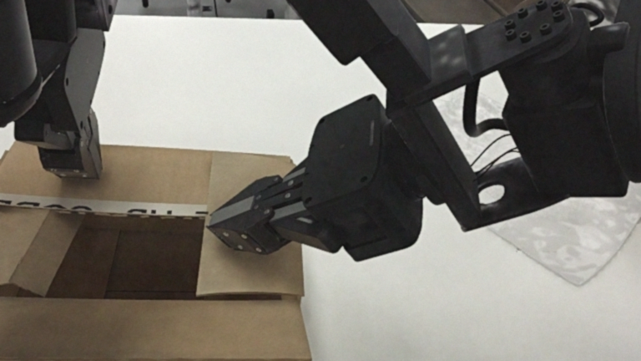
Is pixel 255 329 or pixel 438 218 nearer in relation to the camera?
pixel 255 329

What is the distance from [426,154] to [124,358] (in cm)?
18.3

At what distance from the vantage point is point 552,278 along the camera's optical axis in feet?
1.709

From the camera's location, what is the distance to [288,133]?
61.9cm

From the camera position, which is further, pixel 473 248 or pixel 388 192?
pixel 473 248

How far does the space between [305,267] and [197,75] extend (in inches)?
12.43

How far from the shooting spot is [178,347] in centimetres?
27.9

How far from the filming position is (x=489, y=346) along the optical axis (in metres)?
0.458

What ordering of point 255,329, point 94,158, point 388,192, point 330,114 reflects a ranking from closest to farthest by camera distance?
point 388,192 → point 255,329 → point 330,114 → point 94,158

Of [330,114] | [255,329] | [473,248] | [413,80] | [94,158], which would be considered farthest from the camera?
[473,248]

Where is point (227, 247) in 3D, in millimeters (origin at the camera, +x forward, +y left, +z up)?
(364, 64, -46)

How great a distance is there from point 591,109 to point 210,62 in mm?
551

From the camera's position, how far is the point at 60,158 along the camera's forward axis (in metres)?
0.345

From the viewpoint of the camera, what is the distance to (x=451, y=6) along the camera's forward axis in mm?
1763

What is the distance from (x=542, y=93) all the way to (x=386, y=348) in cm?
27.7

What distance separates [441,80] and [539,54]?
4.2 centimetres

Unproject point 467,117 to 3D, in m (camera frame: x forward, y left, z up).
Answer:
(0.261, -0.073, 0.031)

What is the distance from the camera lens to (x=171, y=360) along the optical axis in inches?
10.58

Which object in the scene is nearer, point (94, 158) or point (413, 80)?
point (413, 80)

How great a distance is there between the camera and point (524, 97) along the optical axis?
0.244 m

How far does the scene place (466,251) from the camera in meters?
0.530

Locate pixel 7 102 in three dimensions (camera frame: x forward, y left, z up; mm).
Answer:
(175, 103, 26)
